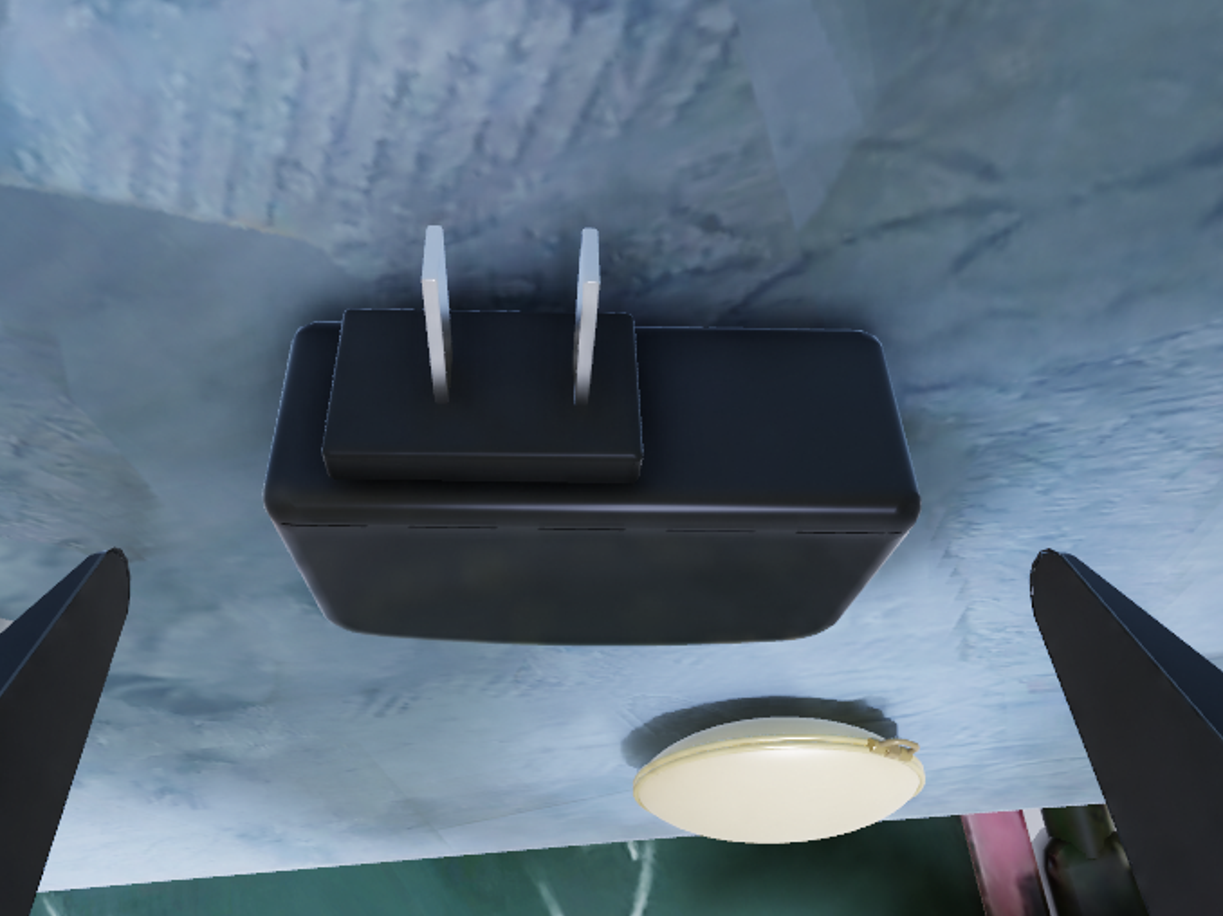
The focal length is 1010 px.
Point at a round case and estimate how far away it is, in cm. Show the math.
Pixel: (789, 779)
Edges: (633, 780), (925, 780)
Size in the image = 925 - 633 = 292 px
Physical size ≈ 5.5 cm
Depth = focal length * physical size / size in the image = 1010 * 5.5 / 292 = 19.0 cm
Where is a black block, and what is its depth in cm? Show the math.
Pixel: (641, 496)
Edges: (274, 430), (907, 445)
Size in the image = sqrt((907 - 274)^2 + (445 - 430)^2) = 633 px
Physical size ≈ 5.9 cm
Depth = focal length * physical size / size in the image = 1010 * 5.9 / 633 = 9.4 cm
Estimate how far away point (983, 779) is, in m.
0.233
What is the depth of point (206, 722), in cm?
20.3
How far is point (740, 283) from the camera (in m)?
0.100
